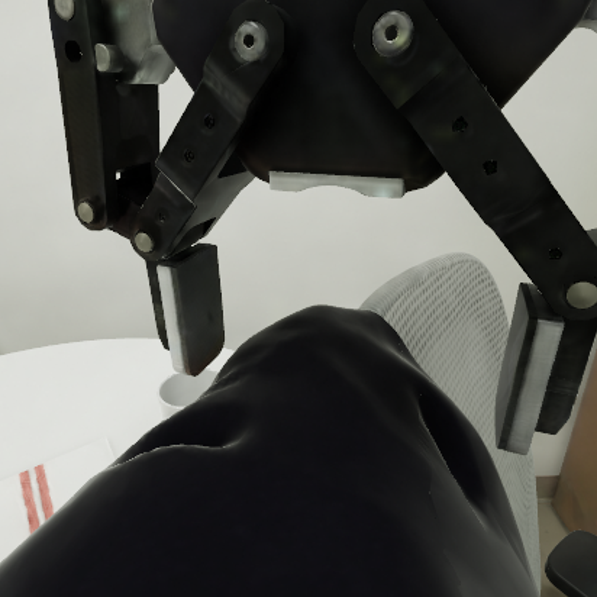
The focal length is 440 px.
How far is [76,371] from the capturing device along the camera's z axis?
2.415 ft

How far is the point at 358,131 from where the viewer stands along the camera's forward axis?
8.7cm

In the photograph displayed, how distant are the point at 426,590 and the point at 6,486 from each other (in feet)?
1.953

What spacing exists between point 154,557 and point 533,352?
80 mm

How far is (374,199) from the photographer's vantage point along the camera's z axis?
3.175 feet

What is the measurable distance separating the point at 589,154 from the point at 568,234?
3.502 feet

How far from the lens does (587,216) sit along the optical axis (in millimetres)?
992

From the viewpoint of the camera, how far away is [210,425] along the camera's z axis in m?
0.103

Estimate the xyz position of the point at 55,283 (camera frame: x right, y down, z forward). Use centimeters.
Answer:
(-58.2, -3.8, 104.1)

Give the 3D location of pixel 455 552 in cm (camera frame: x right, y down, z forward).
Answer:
(3.2, 5.3, 9.1)

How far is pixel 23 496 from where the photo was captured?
497 millimetres

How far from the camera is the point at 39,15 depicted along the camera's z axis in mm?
813

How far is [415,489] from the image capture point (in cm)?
9.6

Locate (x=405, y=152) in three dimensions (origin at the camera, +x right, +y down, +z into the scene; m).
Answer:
(0.021, -0.029, 0.086)

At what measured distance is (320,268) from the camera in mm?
1035

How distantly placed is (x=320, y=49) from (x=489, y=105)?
33 mm
